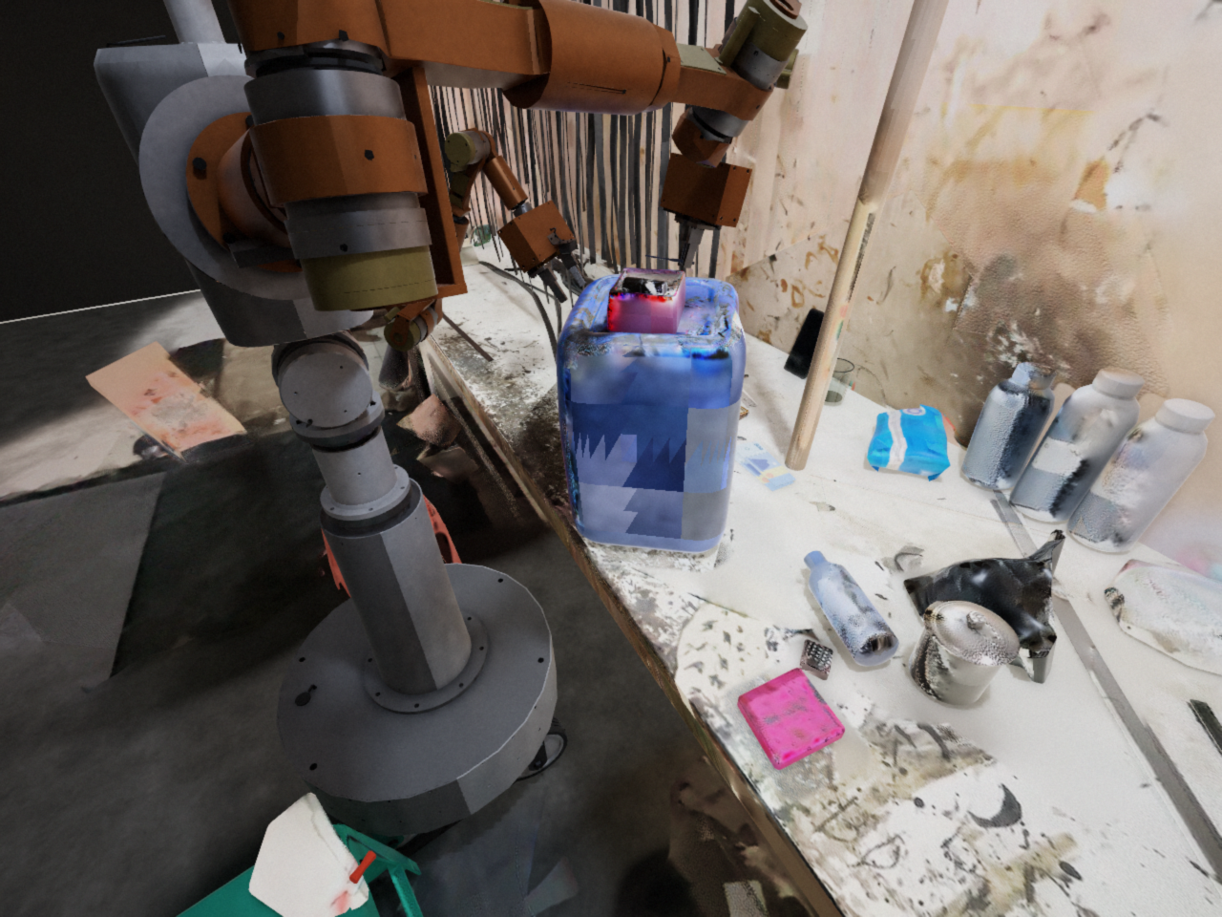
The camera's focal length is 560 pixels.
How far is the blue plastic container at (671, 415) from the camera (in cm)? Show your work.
True size ≈ 23.5 cm
Opposite edges: (557, 400), (738, 419)
Size in the image = √((738 − 557)² + (419 − 400)²) = 182 px
Depth = focal length × true size ÷ size in the image = 560 × 23.5 ÷ 182 = 72.3 cm
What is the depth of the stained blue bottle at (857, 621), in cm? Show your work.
True size ≈ 17.0 cm
Opposite edges: (811, 552), (884, 661)
Size in the image = √((884 − 811)² + (661 − 552)²) = 131 px
Depth = focal length × true size ÷ size in the image = 560 × 17.0 ÷ 131 = 72.7 cm
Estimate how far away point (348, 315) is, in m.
0.640
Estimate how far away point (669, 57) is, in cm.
44.0
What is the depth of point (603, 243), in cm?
152.8
